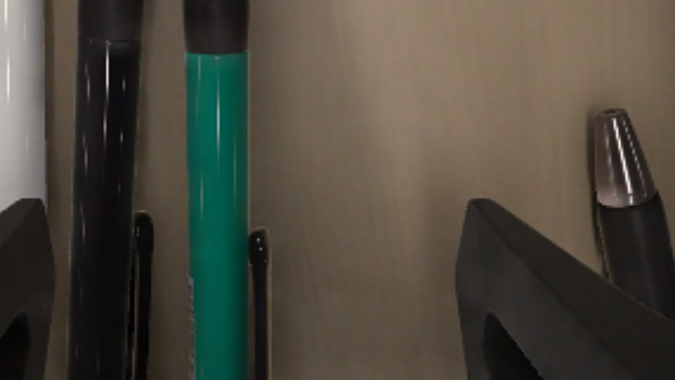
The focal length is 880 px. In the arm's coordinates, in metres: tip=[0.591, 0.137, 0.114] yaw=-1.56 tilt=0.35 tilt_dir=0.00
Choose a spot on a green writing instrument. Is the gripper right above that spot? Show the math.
Green writing instrument: at (223, 355)
Where the gripper would land: (253, 153)
Error right in the picture: about -0.005 m
Error up in the picture: about -0.033 m
Picture right, in the arm's axes = (cos(yaw), sin(yaw)) = (cos(-1.56), sin(-1.56)) = (0.011, -1.000)
Picture up, in the arm's axes = (-sin(yaw), cos(yaw)) = (1.000, 0.011)
Move = error right * picture right + error up * picture up = -0.005 * (0.011, -1.000) + (-0.033) * (1.000, 0.011) = (-0.033, 0.005) m
Goal = tip + move = (0.591, 0.137) + (-0.033, 0.005) = (0.558, 0.142) m
Length of the move = sqrt((-0.033)^2 + 0.005^2) = 0.033 m
Lined up (within 0.02 m)? 0.033 >= 0.02, so no
